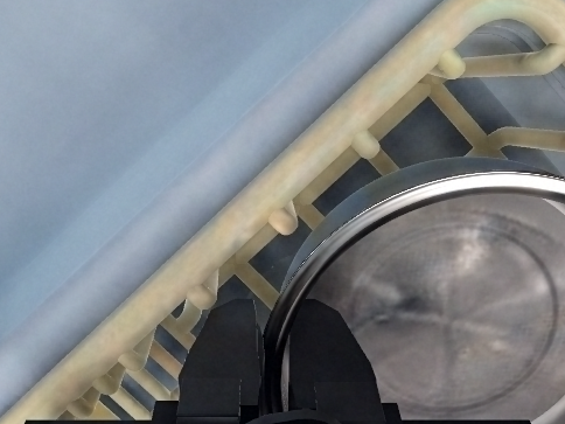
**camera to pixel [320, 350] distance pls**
18.3 cm

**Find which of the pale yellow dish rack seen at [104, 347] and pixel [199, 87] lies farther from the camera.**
pixel [199, 87]

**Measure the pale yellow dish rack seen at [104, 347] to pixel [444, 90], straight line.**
11.6 cm

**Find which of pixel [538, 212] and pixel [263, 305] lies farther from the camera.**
pixel [263, 305]

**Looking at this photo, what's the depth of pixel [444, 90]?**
24.1 cm

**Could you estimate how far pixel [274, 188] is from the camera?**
19.0 cm

